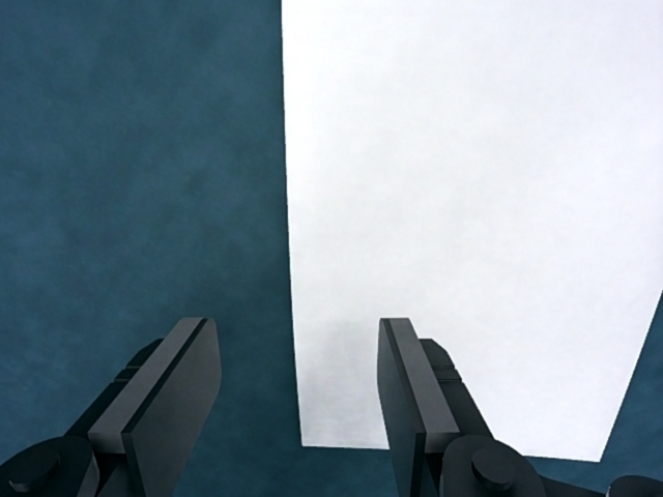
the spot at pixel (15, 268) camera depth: 13.8 centimetres
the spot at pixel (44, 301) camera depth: 14.3 centimetres
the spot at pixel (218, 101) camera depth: 11.8 centimetres
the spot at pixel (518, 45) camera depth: 10.9 centimetres
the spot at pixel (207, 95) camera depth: 11.7 centimetres
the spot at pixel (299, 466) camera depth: 17.5 centimetres
